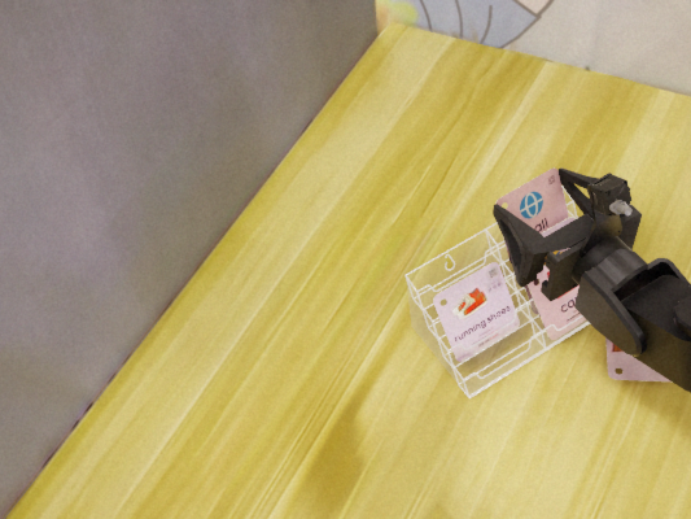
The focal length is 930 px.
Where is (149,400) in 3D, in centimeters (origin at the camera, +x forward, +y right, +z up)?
(97.1, -20.4, -14.7)

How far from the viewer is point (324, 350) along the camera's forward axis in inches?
38.65

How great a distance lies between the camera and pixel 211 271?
106.4cm

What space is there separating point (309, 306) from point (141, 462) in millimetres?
239

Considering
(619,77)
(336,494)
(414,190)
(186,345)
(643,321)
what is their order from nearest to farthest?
(643,321), (336,494), (186,345), (414,190), (619,77)

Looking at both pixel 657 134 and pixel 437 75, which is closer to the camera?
pixel 657 134

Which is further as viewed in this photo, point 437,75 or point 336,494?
point 437,75

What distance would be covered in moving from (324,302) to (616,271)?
33.5cm

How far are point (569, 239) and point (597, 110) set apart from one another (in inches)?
14.32

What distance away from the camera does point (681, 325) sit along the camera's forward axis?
0.748 metres

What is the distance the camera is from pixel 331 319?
1005 mm

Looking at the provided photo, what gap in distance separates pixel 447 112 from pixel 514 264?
0.345 meters

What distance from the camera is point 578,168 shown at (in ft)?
3.583

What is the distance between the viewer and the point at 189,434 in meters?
0.942

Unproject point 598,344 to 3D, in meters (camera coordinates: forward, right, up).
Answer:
(0.947, 0.259, -0.087)

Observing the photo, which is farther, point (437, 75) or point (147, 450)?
point (437, 75)

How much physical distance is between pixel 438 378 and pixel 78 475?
1.225 feet

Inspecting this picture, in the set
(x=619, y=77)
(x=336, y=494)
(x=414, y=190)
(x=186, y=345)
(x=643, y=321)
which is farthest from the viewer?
(x=619, y=77)

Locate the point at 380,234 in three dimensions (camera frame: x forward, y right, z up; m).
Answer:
(1.068, 0.040, 0.029)

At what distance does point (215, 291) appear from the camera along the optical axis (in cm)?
104.6

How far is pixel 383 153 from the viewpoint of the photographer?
1.143 meters

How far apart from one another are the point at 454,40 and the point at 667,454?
0.635 meters

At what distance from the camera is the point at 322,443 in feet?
3.011
